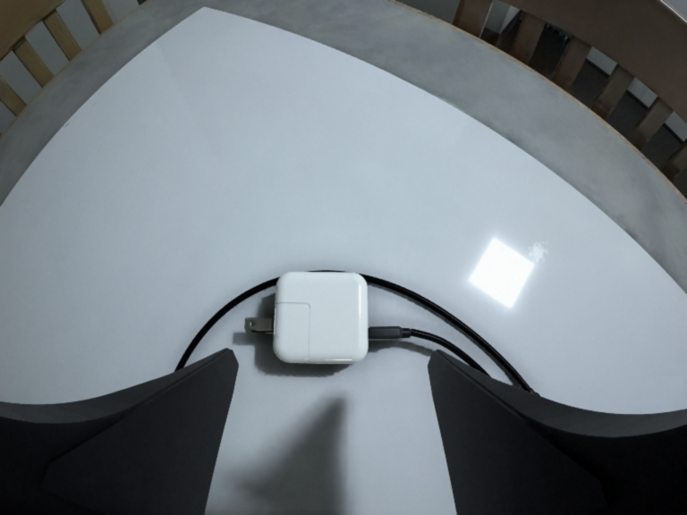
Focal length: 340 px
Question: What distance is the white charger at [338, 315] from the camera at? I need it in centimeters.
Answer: 15.8 cm.

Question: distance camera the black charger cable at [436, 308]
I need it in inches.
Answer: 7.3 in.

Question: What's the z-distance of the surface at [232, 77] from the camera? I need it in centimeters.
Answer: 24.6 cm.

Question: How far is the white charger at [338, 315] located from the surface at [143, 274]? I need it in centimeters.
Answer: 13.2 cm.

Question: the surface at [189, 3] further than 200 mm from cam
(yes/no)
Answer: Yes.

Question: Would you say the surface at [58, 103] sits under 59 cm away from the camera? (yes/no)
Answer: Yes.

